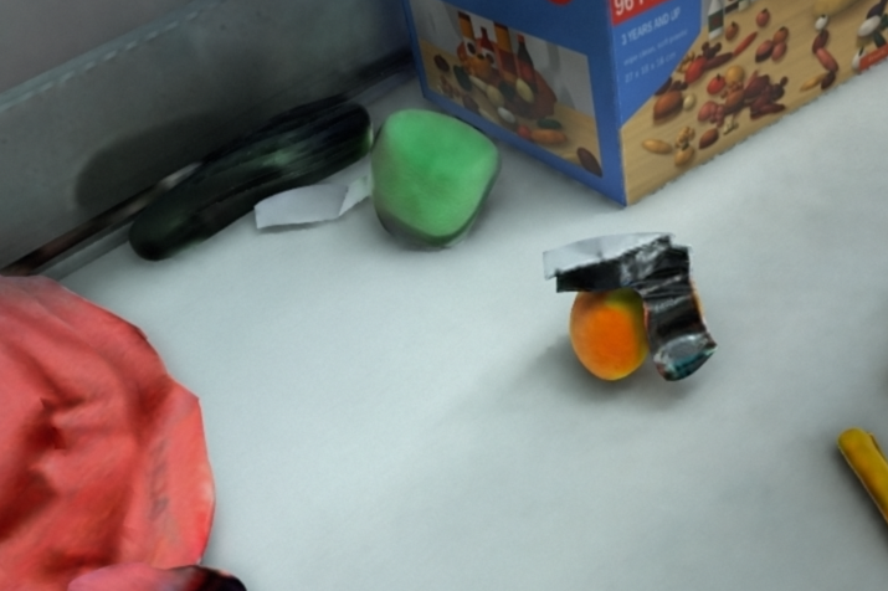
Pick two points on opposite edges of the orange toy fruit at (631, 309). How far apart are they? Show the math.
Physical span ≈ 5.2 cm
Edges: (568, 326), (696, 292)
Span in pixels = √((696 − 568)² + (326 − 292)²) = 132 px
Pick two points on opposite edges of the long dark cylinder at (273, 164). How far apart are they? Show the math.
Physical span ≈ 16.4 cm
Edges: (129, 240), (369, 115)
Span in pixels = √((369 − 129)² + (240 − 115)²) = 271 px
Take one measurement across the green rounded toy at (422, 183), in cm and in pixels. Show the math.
Physical span ≈ 6.9 cm
Edges: (396, 237), (455, 118)
Span in pixels = √((455 − 396)² + (237 − 118)²) = 133 px
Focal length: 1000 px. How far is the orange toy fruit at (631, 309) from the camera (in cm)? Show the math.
Depth = focal length × physical span ÷ span in pixels = 1000 × 5.2 ÷ 132 = 39.4 cm
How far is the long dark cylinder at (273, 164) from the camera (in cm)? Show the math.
Depth = focal length × physical span ÷ span in pixels = 1000 × 16.4 ÷ 271 = 60.5 cm
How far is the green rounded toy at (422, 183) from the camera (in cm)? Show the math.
Depth = focal length × physical span ÷ span in pixels = 1000 × 6.9 ÷ 133 = 51.9 cm
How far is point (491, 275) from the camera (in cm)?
49.7
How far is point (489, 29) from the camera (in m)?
0.540
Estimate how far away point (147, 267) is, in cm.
57.0
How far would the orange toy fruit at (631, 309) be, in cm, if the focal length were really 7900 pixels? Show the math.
Depth = focal length × physical span ÷ span in pixels = 7900 × 5.2 ÷ 132 = 311.2 cm
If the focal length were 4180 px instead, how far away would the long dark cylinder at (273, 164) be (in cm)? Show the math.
Depth = focal length × physical span ÷ span in pixels = 4180 × 16.4 ÷ 271 = 253.0 cm
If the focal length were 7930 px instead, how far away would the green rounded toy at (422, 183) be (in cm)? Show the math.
Depth = focal length × physical span ÷ span in pixels = 7930 × 6.9 ÷ 133 = 411.4 cm
